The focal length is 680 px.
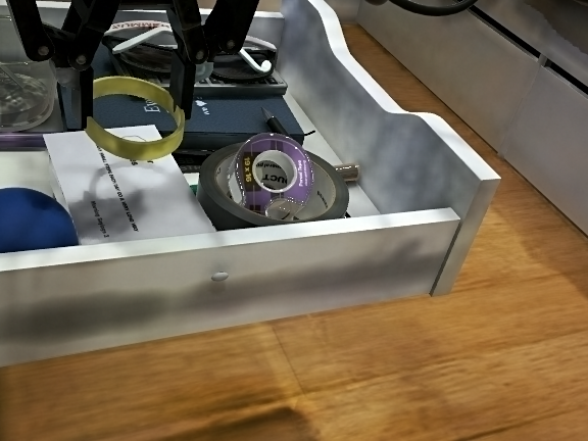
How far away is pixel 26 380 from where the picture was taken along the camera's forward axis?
936mm

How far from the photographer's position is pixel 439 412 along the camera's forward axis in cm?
102.0

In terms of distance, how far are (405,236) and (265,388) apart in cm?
62.9

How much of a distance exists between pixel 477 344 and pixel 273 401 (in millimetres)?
383

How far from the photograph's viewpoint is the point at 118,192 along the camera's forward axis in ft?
1.401

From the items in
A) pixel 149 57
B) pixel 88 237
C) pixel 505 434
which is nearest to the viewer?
pixel 88 237

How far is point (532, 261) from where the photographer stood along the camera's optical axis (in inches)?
53.74

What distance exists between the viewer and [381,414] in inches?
39.26

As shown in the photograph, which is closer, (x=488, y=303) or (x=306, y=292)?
(x=306, y=292)

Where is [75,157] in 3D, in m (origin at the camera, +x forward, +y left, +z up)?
(0.449, 0.142, 0.041)

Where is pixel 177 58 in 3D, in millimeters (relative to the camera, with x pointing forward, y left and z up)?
(400, 68, 94)

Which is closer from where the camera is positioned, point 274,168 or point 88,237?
point 88,237

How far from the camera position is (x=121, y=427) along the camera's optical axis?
2.972 feet

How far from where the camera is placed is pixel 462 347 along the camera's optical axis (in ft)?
3.731

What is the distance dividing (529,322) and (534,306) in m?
0.048

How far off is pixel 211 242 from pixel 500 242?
113.2cm

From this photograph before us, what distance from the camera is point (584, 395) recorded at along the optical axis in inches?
43.36
